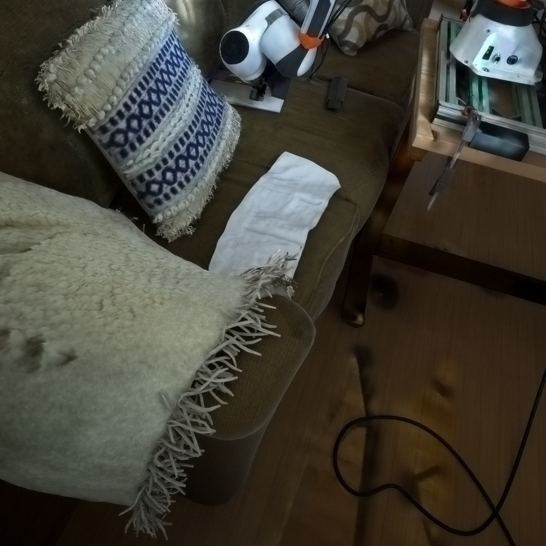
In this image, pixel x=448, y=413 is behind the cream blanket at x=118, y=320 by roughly 0.88 m.
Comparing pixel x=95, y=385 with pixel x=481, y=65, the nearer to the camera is pixel x=95, y=385.
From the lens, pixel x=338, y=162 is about 1.39 m away.
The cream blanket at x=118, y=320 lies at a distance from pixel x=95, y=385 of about 0.09 m.
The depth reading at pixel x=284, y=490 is 1.30 m.
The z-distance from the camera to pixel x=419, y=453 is 1.43 m.
